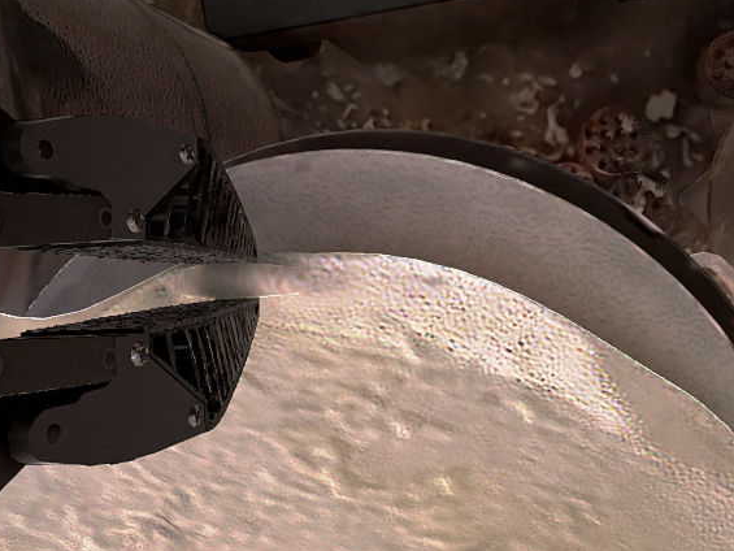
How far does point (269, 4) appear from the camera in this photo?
819 millimetres

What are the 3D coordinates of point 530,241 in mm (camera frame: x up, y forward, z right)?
(14, 267, 69)

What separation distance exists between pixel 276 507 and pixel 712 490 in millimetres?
170

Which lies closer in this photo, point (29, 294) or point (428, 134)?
point (428, 134)

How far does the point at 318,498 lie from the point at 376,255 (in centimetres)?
11.1

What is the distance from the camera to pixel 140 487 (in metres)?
0.29

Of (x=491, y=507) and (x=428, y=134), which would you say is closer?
(x=491, y=507)

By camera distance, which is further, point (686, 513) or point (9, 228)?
point (686, 513)

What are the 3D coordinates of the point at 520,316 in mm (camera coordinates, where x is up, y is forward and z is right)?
(-14, 215, 51)

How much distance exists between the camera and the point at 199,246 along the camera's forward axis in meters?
0.16

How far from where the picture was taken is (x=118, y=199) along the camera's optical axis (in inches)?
5.19

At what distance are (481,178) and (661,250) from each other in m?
0.10

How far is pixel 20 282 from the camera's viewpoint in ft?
1.57

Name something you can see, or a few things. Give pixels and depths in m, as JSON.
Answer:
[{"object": "honeycomb briquette", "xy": [635, 120], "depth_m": 0.908}]

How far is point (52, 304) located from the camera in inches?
13.01

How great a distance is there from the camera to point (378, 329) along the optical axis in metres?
0.23

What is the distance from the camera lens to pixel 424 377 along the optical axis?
0.770 ft

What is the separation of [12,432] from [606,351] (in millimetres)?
167
